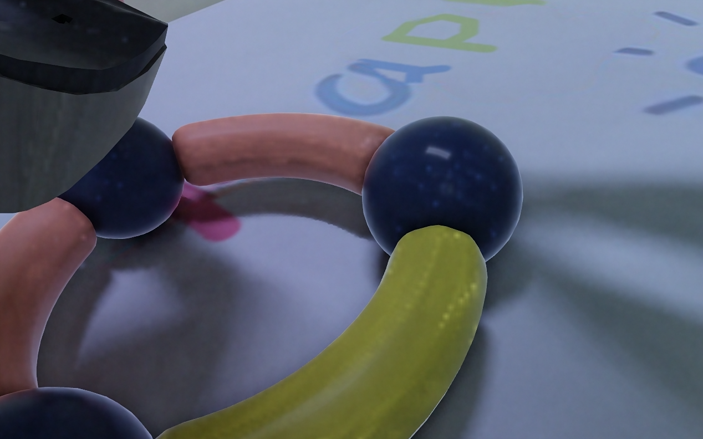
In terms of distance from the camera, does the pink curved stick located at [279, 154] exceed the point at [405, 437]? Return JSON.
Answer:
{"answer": true}
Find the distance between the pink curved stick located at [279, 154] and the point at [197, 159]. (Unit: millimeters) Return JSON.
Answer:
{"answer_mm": 23}
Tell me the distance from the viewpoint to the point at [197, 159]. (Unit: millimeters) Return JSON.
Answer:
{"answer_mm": 132}
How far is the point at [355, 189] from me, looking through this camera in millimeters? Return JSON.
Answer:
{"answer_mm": 123}
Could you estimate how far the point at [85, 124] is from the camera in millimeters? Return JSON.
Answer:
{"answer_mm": 58}
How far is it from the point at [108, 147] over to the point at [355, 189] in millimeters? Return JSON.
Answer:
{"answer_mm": 67}
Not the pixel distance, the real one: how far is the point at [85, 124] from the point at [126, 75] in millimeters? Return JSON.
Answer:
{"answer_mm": 8}
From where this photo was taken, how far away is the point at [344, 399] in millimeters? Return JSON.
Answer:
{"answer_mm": 66}
